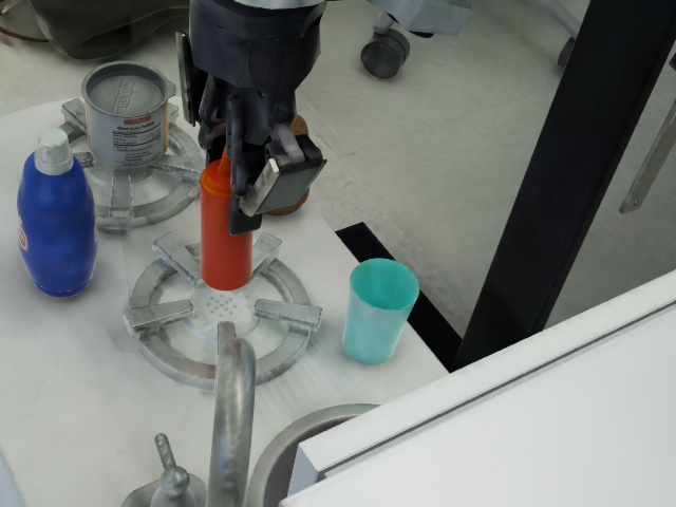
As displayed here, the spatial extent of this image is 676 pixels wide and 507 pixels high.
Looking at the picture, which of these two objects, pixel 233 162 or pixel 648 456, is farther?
pixel 233 162

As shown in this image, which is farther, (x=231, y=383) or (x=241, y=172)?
(x=241, y=172)

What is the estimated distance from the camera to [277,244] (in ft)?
2.585

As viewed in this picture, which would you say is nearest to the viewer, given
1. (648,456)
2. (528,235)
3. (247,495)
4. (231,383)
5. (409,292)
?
(648,456)

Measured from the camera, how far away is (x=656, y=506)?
254 millimetres

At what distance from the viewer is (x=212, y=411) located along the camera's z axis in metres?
0.709

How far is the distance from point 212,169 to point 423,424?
42.1cm

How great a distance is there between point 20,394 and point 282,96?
0.916 feet

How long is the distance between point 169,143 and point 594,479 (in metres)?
0.675

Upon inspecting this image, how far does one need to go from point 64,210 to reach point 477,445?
495 mm

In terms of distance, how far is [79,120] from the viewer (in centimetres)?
85.3

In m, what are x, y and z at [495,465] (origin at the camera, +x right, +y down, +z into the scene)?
(0.038, 0.051, 0.256)

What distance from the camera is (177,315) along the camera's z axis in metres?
0.731

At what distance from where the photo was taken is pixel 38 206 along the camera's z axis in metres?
0.695

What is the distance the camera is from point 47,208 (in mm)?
695

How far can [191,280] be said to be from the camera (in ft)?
2.493

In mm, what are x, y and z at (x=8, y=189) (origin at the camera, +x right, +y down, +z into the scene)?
(-257, -50, 821)
